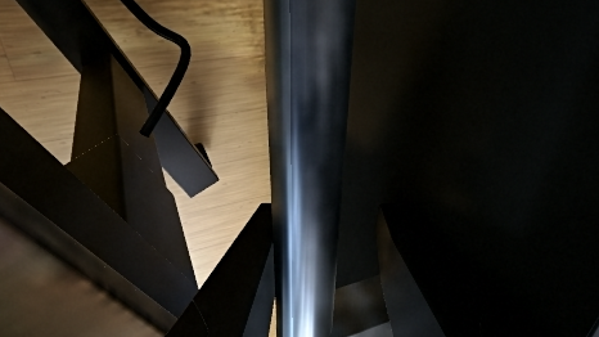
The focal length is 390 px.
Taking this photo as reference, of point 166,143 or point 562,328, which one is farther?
point 166,143

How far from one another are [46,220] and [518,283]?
0.167 metres

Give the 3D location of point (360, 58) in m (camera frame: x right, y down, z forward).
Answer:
(0.016, -0.029, 0.104)

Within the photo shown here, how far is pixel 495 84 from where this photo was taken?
65 mm

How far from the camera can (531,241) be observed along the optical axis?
6.5 cm

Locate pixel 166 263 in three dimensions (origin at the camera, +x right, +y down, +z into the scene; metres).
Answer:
(-0.091, 0.064, 0.270)

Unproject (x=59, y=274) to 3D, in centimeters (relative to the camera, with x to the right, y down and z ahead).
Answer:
(-9.4, 4.2, 15.6)

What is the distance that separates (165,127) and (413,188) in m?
0.717

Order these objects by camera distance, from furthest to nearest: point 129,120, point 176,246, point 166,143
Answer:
1. point 166,143
2. point 129,120
3. point 176,246

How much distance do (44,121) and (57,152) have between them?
74 mm

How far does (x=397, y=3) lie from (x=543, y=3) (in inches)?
1.38

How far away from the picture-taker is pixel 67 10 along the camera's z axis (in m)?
0.594

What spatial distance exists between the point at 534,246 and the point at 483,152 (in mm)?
18

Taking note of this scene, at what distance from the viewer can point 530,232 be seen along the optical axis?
0.214ft

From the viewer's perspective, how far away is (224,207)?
1.085 metres

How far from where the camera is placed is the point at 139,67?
81.9cm

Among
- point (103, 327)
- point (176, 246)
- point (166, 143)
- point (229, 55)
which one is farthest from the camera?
point (229, 55)

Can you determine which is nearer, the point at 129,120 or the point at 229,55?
the point at 129,120

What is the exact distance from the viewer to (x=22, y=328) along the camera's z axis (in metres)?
0.161

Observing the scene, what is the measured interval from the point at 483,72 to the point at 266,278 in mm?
57

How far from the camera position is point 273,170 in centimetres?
7.2

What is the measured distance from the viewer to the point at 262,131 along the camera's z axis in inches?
39.77

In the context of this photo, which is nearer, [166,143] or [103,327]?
[103,327]
